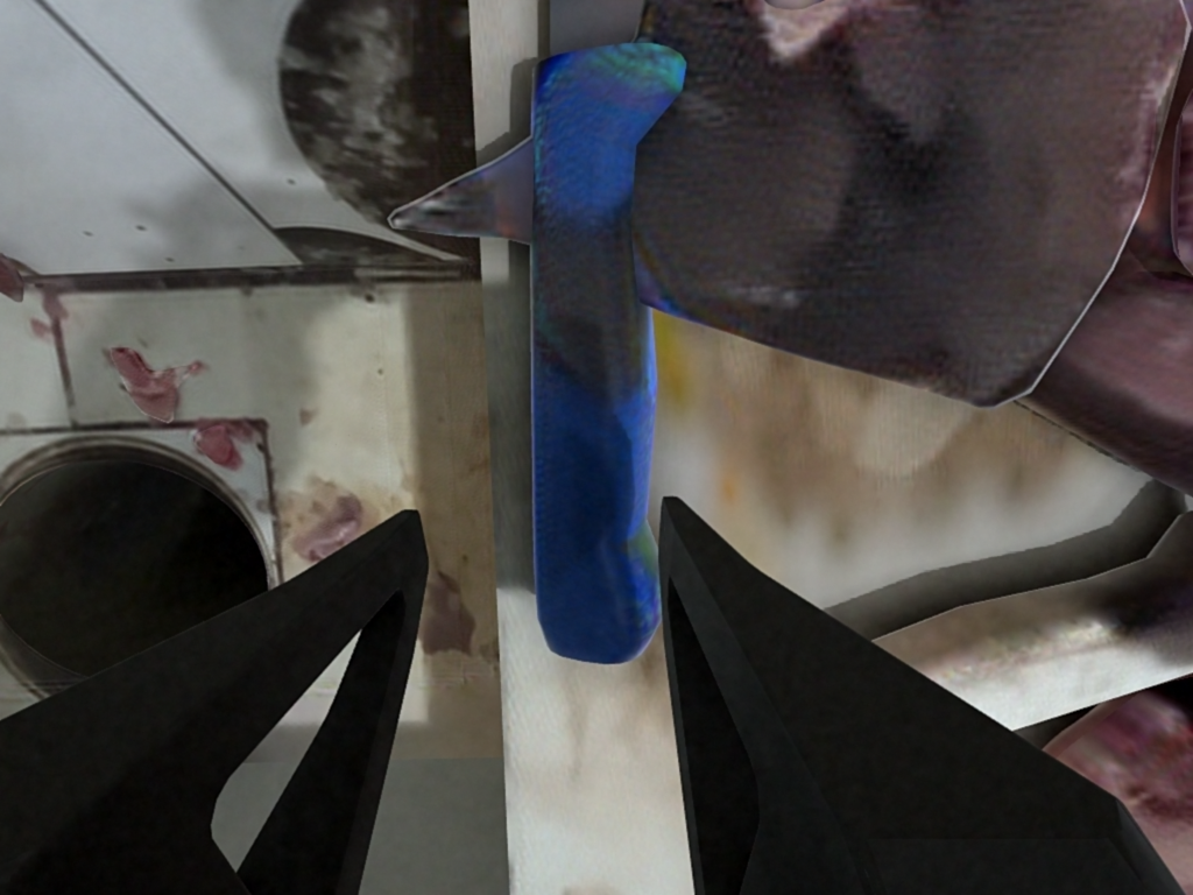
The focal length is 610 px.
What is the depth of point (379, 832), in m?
0.425
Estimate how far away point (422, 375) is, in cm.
44.5
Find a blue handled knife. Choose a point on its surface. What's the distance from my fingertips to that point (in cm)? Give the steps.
Where the fingertips would meet: pixel (541, 529), depth ≈ 11.3 cm
Blue handled knife: pixel (627, 80), depth ≈ 11.3 cm
Ahead = object depth - fingertip depth = 11.3 - 11.3 = 0.0 cm
Right of the fingertips ≈ 1.6 cm
Down from the fingertips ≈ -8.4 cm
Straight-line distance = √(ahead² + right² + down²) = √(0.0² + 1.6² + (-8.4)²) = 8.6 cm
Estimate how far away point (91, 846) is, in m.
0.042
